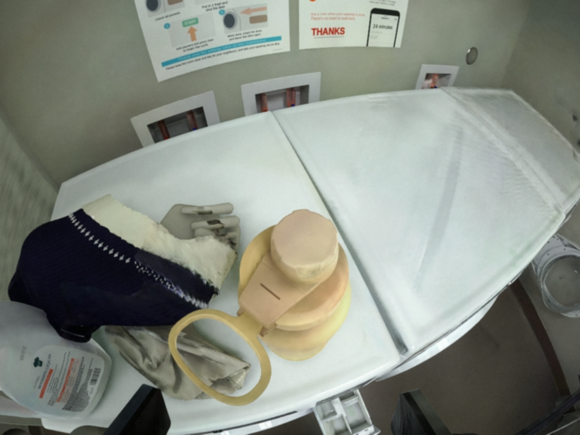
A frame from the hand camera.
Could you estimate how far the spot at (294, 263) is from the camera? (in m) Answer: 0.134 m
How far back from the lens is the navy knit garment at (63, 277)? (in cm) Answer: 22.9 cm
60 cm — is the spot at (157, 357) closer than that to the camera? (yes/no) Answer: yes
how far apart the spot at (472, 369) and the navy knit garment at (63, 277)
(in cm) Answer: 192.4 cm
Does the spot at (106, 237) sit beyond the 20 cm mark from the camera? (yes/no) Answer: yes
